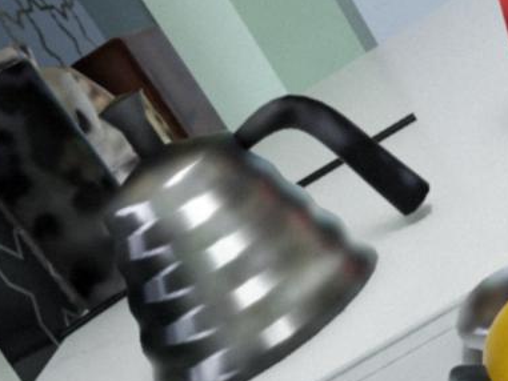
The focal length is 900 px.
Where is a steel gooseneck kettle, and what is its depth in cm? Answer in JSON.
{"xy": [243, 296], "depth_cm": 47.6}
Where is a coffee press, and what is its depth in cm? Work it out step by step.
Position in the image: (2, 120)
Opposite edges: (11, 214), (96, 150)
Apparent size = √((96 − 11)² + (214 − 150)²) = 106 px
Actual size ≈ 9.8 cm
Depth = focal length × actual size ÷ apparent size = 900 × 9.8 ÷ 106 = 83.2 cm
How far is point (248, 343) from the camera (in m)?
0.476
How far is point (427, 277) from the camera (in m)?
0.464
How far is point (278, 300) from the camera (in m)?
0.478
